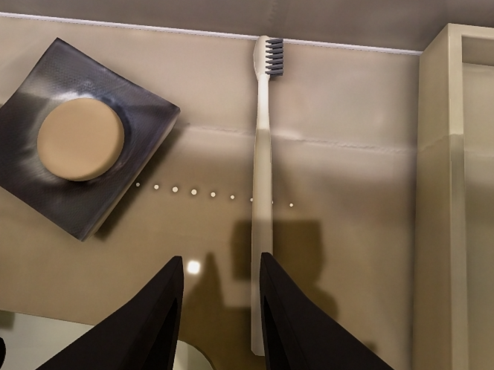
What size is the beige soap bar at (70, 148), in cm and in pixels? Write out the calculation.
Real span ≈ 4.7 cm
Opposite edges: (49, 170), (111, 109)
Span in the image = √((111 − 49)² + (170 − 109)²) = 87 px
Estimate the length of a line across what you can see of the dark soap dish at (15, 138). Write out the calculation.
Real span ≈ 8.8 cm
Opposite edges: (22, 201), (111, 70)
Span in the image = √((111 − 22)² + (201 − 70)²) = 158 px
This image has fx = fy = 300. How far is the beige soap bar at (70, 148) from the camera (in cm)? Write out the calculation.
Distance from the camera = focal length × real span ÷ span in the image = 300 × 4.7 ÷ 87 = 16.2 cm
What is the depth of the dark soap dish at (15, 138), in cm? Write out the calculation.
Distance from the camera = focal length × real span ÷ span in the image = 300 × 8.8 ÷ 158 = 16.7 cm
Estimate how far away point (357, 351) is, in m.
0.054
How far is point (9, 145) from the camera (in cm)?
16.8
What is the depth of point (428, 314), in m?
0.144
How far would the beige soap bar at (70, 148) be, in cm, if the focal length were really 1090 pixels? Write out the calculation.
Distance from the camera = focal length × real span ÷ span in the image = 1090 × 4.7 ÷ 87 = 58.9 cm
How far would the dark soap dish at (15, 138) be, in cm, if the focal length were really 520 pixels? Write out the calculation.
Distance from the camera = focal length × real span ÷ span in the image = 520 × 8.8 ÷ 158 = 29.0 cm
